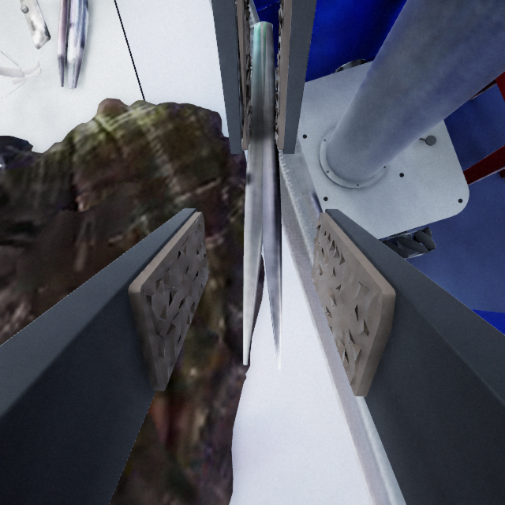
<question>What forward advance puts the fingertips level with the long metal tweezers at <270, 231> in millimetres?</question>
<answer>22</answer>
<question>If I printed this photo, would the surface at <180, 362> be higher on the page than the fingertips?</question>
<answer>no</answer>
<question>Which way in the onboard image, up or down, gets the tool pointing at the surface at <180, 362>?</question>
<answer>down</answer>
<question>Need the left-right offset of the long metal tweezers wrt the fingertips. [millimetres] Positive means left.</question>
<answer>-4</answer>
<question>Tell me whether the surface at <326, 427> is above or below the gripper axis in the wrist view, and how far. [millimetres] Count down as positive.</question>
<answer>173</answer>
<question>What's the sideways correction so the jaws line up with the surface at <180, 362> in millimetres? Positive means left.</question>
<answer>61</answer>
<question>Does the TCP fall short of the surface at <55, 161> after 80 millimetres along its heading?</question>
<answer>yes</answer>
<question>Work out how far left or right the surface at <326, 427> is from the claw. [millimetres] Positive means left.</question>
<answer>-54</answer>
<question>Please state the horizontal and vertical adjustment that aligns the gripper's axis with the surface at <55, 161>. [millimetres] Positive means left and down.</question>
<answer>[171, -16]</answer>
